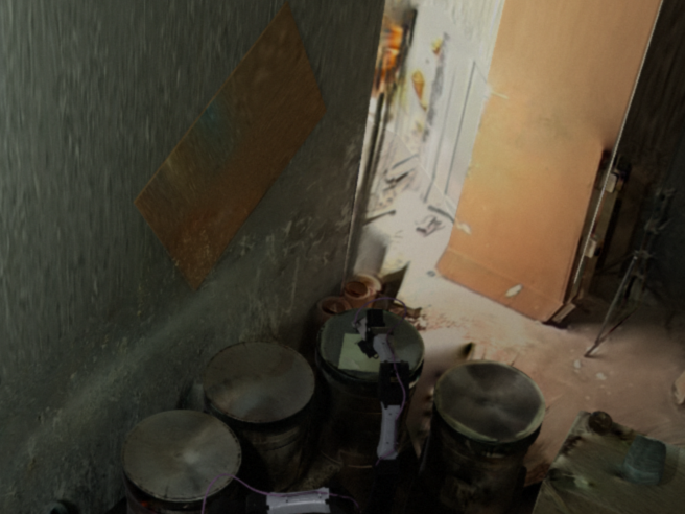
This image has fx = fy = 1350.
Looking at this photo, what's the depth of the round metal drum @ (x=244, y=379) (m)? Leave out the unit. 4.62
Point (x=285, y=404) is how far from the camera (m)? Leave out the unit. 4.55
Range to point (x=498, y=382) (m)? Leave out the unit. 4.74
